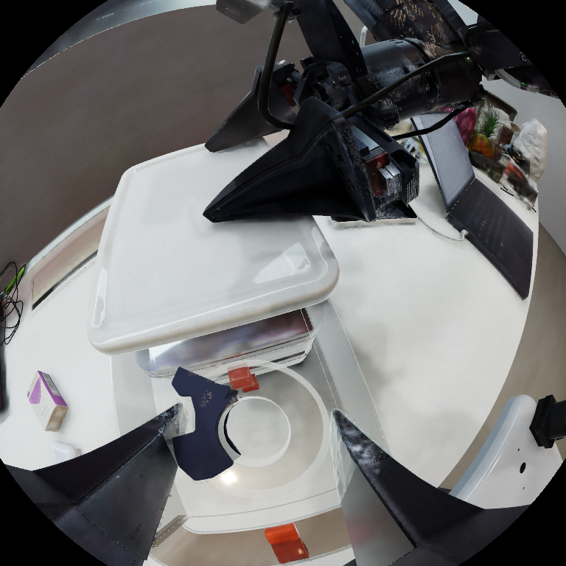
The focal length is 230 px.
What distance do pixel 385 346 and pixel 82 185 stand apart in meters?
0.578

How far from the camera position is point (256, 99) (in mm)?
135

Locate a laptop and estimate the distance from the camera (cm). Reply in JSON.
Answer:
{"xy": [500, 223], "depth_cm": 34.4}

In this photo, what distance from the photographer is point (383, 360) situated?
233 millimetres

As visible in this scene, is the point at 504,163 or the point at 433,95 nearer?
the point at 433,95

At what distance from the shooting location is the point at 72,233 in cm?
34.1

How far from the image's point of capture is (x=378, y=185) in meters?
0.080

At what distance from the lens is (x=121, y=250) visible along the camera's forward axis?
0.372 ft

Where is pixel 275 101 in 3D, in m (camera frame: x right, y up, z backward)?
(-0.006, 0.144, -0.142)

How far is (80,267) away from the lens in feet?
0.980

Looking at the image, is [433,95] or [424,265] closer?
[433,95]

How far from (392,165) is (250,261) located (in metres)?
0.075

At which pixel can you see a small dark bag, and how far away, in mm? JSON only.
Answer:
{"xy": [485, 165], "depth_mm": 480}

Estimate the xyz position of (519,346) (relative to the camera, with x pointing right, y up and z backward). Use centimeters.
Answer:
(160.0, -43.0, -90.7)

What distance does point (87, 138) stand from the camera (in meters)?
0.243

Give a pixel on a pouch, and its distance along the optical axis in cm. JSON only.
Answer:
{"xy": [510, 180], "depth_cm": 43.5}

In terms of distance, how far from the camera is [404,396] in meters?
0.210

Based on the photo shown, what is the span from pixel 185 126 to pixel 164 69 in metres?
0.136

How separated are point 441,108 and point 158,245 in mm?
979

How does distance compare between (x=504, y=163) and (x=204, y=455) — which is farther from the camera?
(x=504, y=163)

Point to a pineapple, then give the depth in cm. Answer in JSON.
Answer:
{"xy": [486, 144], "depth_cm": 46.2}
